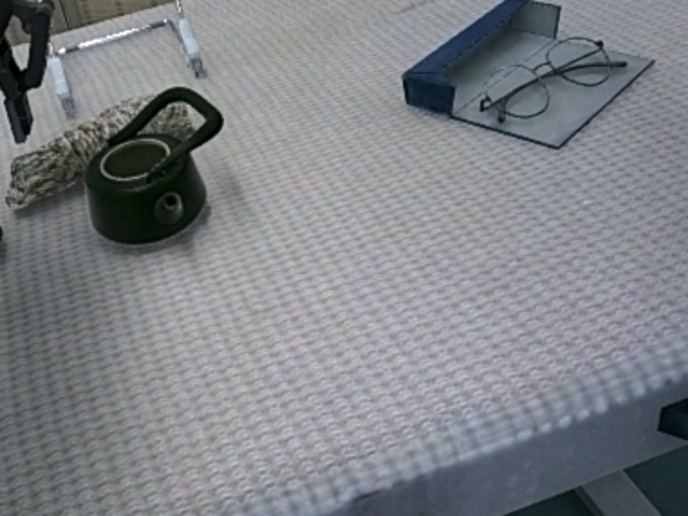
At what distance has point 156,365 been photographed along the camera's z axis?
493 millimetres

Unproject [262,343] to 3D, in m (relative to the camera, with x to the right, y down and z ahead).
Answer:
(-0.057, 0.054, 0.502)

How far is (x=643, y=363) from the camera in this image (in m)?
0.475

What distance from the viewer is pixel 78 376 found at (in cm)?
48.9

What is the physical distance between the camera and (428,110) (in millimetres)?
693

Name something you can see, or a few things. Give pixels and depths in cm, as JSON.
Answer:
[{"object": "blue glasses case", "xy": [464, 64], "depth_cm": 74.6}, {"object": "eyeglasses", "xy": [524, 101], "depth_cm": 67.0}]

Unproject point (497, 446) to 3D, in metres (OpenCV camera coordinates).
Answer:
(0.076, 0.099, 0.451)

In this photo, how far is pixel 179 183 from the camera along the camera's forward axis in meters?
0.567

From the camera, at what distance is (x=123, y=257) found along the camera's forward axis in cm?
57.7

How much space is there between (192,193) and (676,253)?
32.9 centimetres

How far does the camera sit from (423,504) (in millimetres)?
457

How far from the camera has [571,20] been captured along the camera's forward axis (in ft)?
2.611
